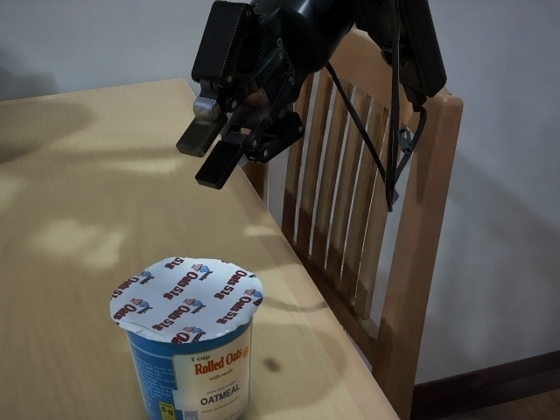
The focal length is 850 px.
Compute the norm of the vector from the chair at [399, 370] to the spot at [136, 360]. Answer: They're about 19.0in apart.
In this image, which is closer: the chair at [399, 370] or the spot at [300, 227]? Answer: The chair at [399, 370], it seems.
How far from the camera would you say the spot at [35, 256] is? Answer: The depth is 30.4in.
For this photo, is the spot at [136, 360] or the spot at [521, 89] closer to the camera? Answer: The spot at [136, 360].
